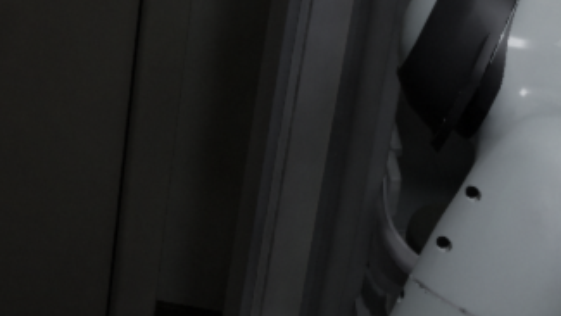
does the camera sit more than 7m from the spot at pixel (x=308, y=6)
Write 1 for yes and 0 for no.
Answer:
0
how far is the spot at pixel (x=220, y=258) from the spot at pixel (x=504, y=82) in real life
A rough figure will do.
Answer:
1.6m.
Judge whether the spot at pixel (x=504, y=82) lies more than 3m away from the camera. Write 1 for yes and 0 for no.
Answer:
0
Looking at this photo, what's the depth of the spot at pixel (x=12, y=111)? A rough figure will do.
Answer:
3.5m.
